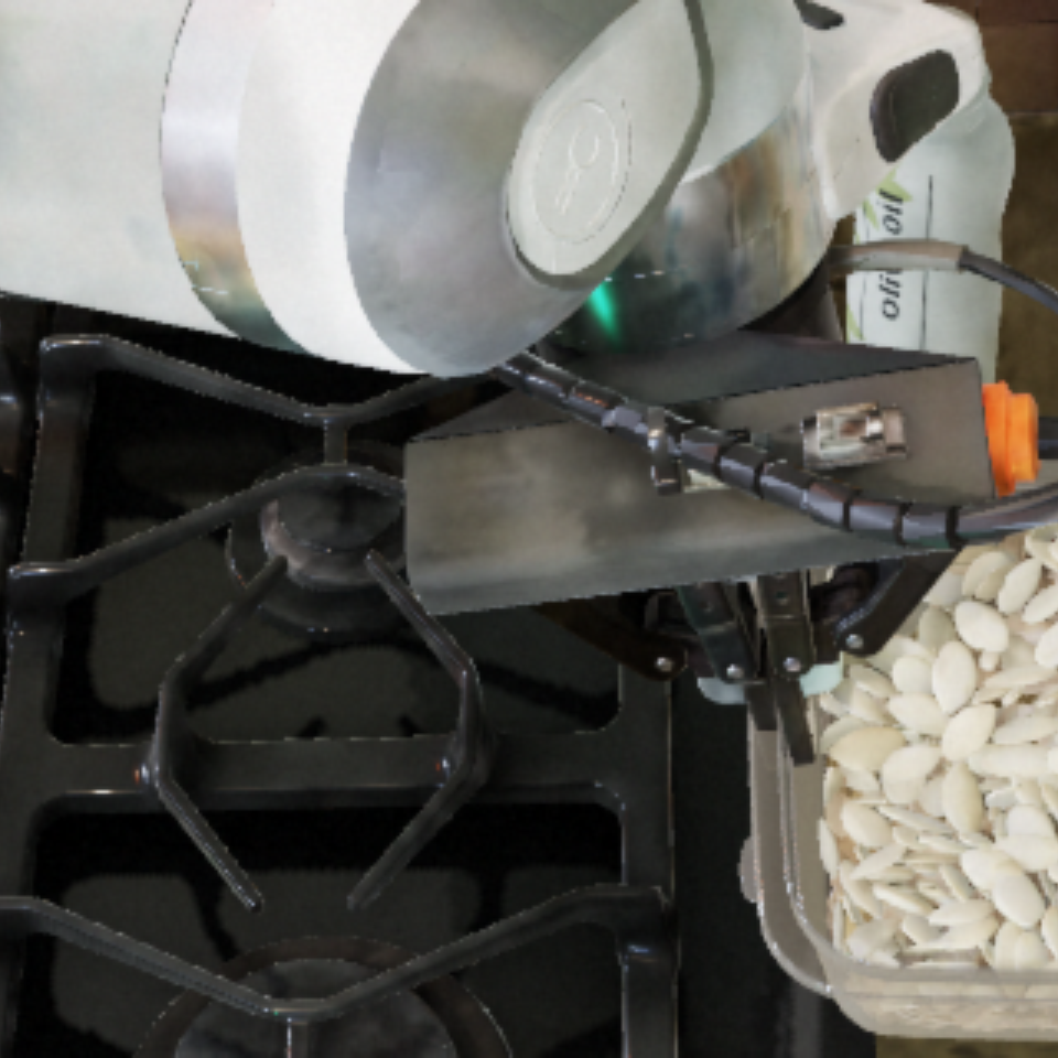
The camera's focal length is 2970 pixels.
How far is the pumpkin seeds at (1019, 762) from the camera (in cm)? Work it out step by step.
True size: about 1.8 cm
Endpoints: (982, 762), (1048, 762)
Apparent size = 1048 - 982 = 66 px
Distance from the camera = focal length * true size / apparent size = 2970 * 1.8 / 66 = 81.0 cm
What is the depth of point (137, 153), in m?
0.591
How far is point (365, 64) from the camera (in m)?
0.562
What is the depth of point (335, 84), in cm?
56.3
